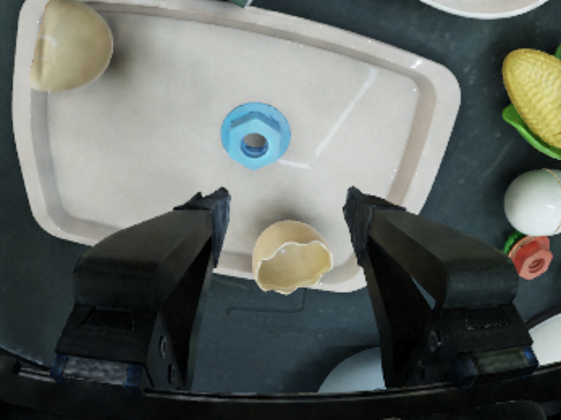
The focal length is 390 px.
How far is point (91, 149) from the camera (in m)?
0.192
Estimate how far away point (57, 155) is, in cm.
19.5
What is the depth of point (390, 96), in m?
0.175
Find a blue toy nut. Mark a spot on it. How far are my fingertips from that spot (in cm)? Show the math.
Where the fingertips would meet: at (288, 196), depth ≈ 15.1 cm
Blue toy nut: at (278, 131), depth ≈ 17.3 cm
Ahead = object depth - fingertip depth = 17.3 - 15.1 = 2.2 cm
Right of the fingertips ≈ -0.3 cm
Down from the fingertips ≈ -3.1 cm
Distance = √(ahead² + right² + down²) = √(2.2² + (-0.3)² + (-3.1)²) = 3.8 cm
